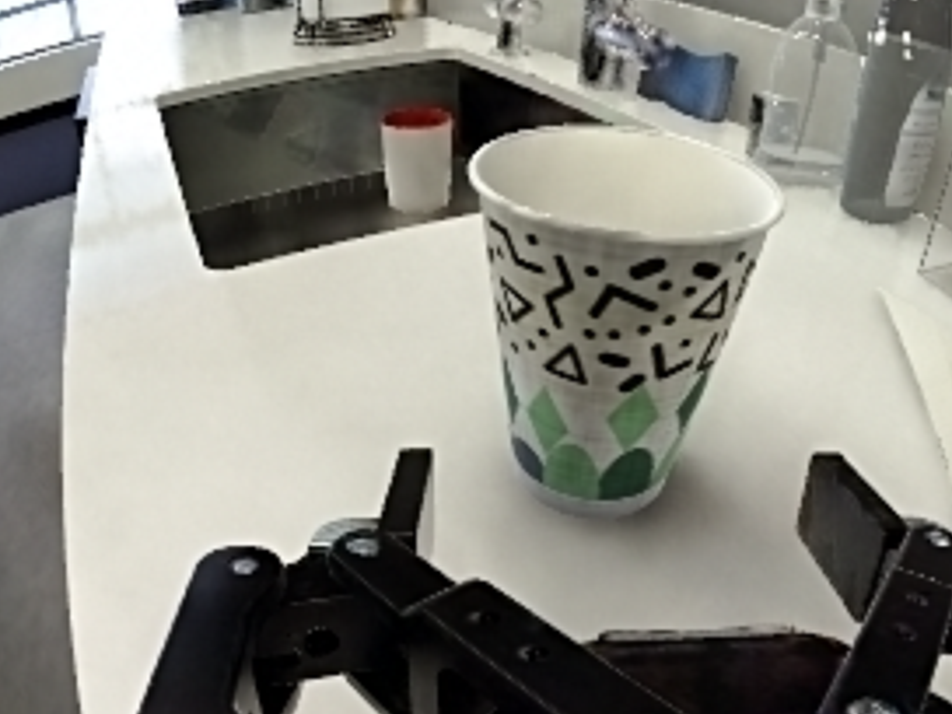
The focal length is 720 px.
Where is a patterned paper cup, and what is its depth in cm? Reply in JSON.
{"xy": [579, 215], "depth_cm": 23.9}
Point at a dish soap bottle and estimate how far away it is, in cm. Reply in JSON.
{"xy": [897, 75], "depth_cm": 37.4}
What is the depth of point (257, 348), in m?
0.323
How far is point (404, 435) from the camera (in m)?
0.275
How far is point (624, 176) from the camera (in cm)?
23.2
